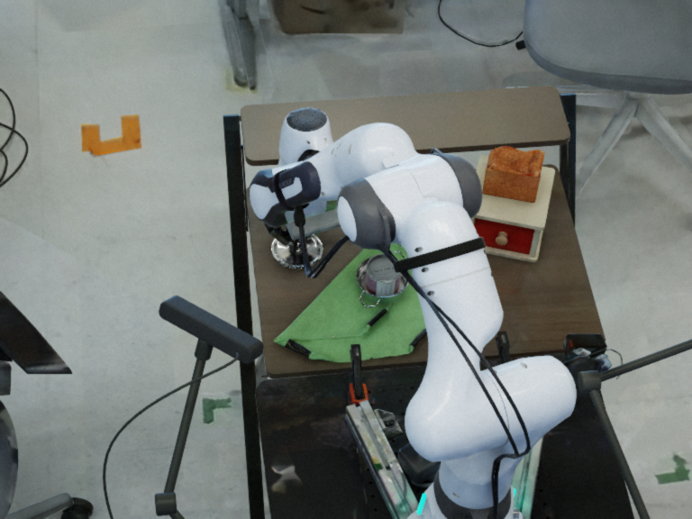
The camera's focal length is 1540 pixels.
Q: How far from the camera would you say the steel pot at (361, 277) is (m)? Tell me briefly.
A: From the lens, the steel pot at (361, 277) is about 2.89 m away.
Q: How far from the camera would you say point (632, 309) is (m)? Tell me briefly.
A: From the lens, point (632, 309) is about 3.77 m away.
Q: How far from the camera would you say point (252, 130) is (m)? Tell me briefly.
A: From the lens, point (252, 130) is about 2.95 m away.
